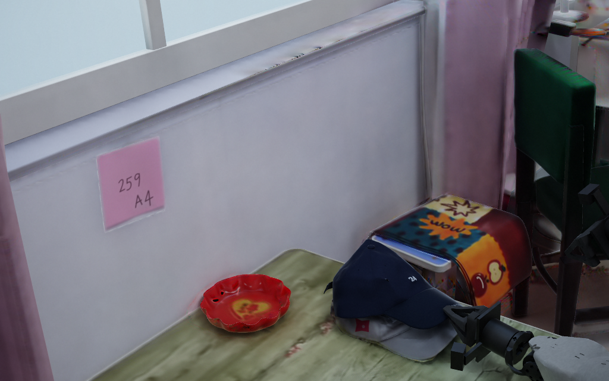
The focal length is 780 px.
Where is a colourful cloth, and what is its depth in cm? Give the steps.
Location: (495, 253)
Opposite edges: (414, 208), (524, 279)
Apparent span = √((524 − 414)² + (279 − 208)²) = 131 px
Physical span ≈ 35.2 cm
Depth = focal length × physical span / apparent span = 780 × 35.2 / 131 = 209.6 cm
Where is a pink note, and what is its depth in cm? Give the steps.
Location: (121, 197)
Opposite edges: (127, 145), (135, 220)
Apparent span = √((135 − 127)² + (220 − 145)²) = 75 px
Physical span ≈ 15.1 cm
Depth = focal length × physical span / apparent span = 780 × 15.1 / 75 = 157.0 cm
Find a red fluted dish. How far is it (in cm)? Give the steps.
Location: (252, 308)
Opposite edges: (200, 305), (289, 301)
Apparent span = √((289 − 200)² + (305 − 301)²) = 89 px
Physical span ≈ 19.1 cm
Depth = focal length × physical span / apparent span = 780 × 19.1 / 89 = 167.4 cm
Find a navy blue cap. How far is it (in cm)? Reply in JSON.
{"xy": [368, 287], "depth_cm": 154.1}
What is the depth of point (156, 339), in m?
1.612
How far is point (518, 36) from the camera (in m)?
2.230
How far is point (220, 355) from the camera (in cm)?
154.8
